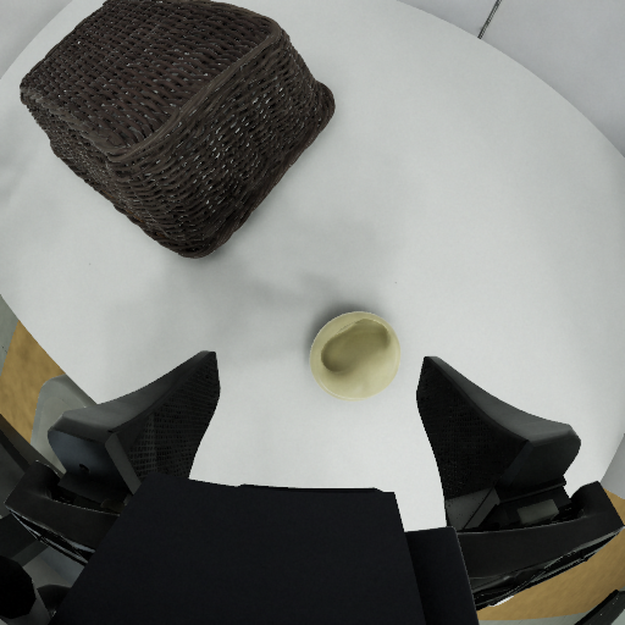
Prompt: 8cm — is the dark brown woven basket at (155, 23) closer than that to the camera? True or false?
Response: False.

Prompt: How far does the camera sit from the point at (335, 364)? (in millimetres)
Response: Approx. 199mm.

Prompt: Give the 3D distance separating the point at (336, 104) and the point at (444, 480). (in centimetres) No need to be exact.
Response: Approx. 28cm.

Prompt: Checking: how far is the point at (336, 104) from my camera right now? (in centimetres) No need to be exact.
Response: Approx. 23cm.

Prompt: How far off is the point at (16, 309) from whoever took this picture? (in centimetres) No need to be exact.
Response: Approx. 23cm.

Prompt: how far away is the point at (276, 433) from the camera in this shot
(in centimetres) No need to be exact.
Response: Approx. 22cm.

